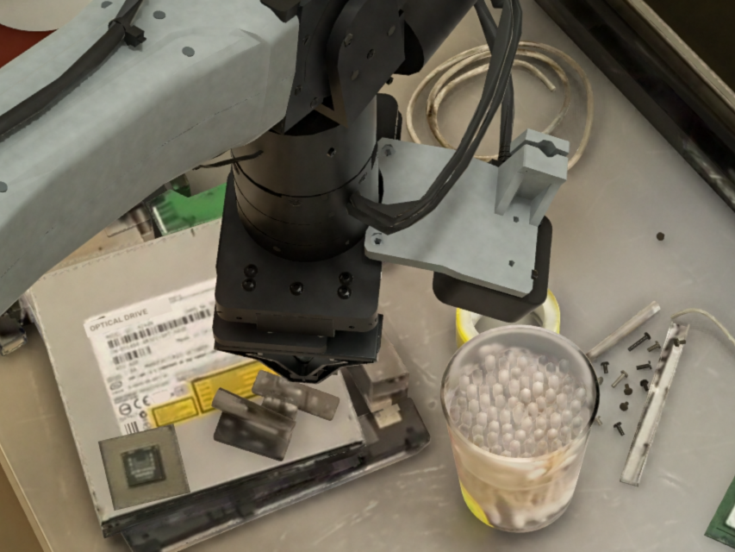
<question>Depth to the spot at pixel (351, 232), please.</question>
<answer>Around 1.05 metres.</answer>
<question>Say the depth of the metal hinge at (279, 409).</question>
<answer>Its depth is about 1.23 metres.</answer>
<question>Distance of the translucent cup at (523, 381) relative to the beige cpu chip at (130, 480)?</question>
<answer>Looks like 0.19 metres.</answer>
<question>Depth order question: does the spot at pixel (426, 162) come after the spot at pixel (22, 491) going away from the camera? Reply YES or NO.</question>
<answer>NO</answer>
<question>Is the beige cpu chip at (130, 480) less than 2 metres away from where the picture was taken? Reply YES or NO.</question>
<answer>YES</answer>
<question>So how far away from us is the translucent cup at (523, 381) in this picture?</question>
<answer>1.18 metres or so.</answer>
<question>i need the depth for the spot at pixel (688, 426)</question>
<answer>Maybe 1.24 metres.</answer>
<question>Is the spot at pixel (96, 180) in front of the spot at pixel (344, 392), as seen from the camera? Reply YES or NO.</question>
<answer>YES</answer>
